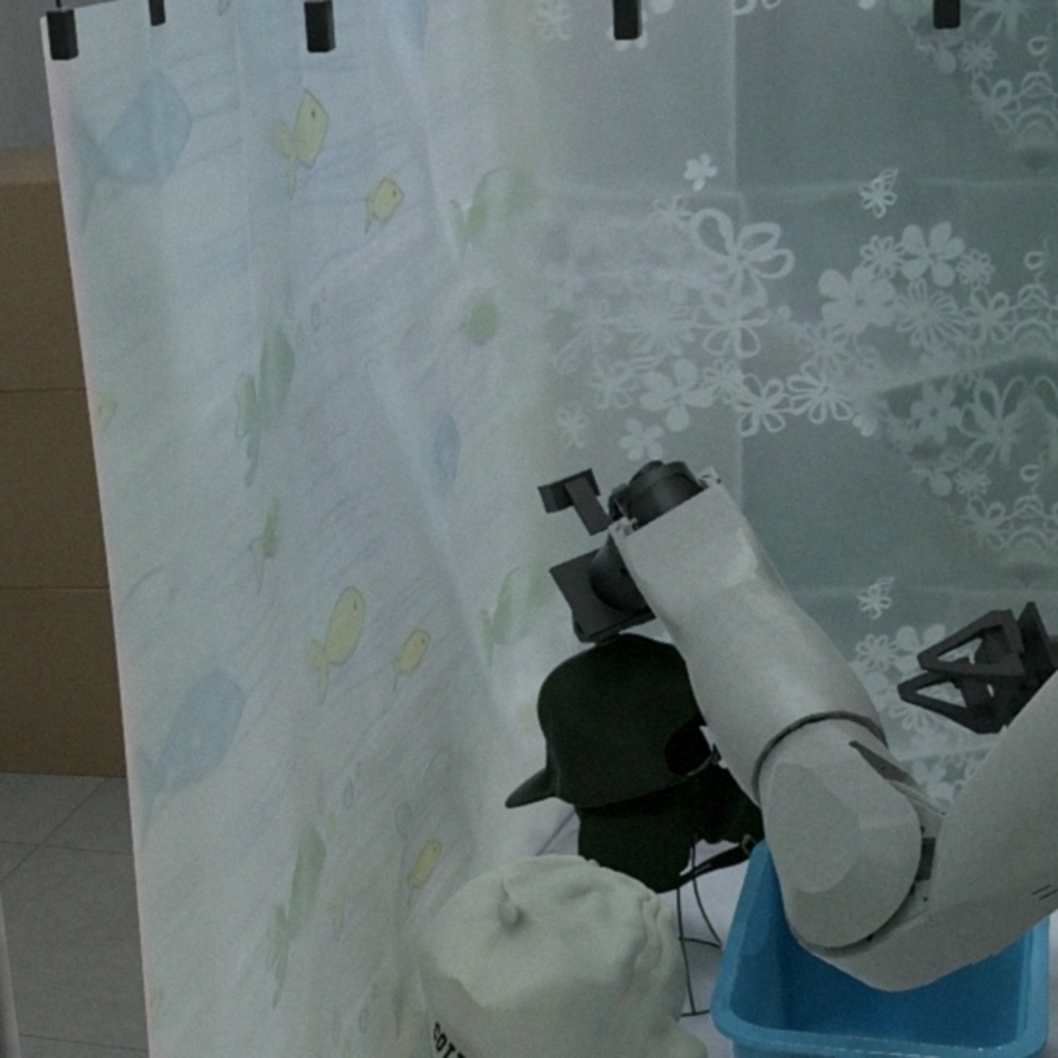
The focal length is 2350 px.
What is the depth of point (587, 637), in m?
1.892
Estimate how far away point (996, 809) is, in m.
1.352
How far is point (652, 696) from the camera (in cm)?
193.5
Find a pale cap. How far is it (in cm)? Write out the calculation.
Location: (544, 922)
Opposite edges: (418, 950), (633, 966)
Size in the image = sqrt((633 - 418)^2 + (966 - 950)^2) = 216 px
Real size: about 14.9 cm
Depth = focal length * real size / size in the image = 2350 * 14.9 / 216 = 162.1 cm
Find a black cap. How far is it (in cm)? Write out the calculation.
Location: (626, 700)
Opposite edges: (567, 658), (620, 800)
Size in the image = sqrt((620 - 567)^2 + (800 - 658)^2) = 152 px
Real size: about 13.2 cm
Depth = focal length * real size / size in the image = 2350 * 13.2 / 152 = 204.1 cm
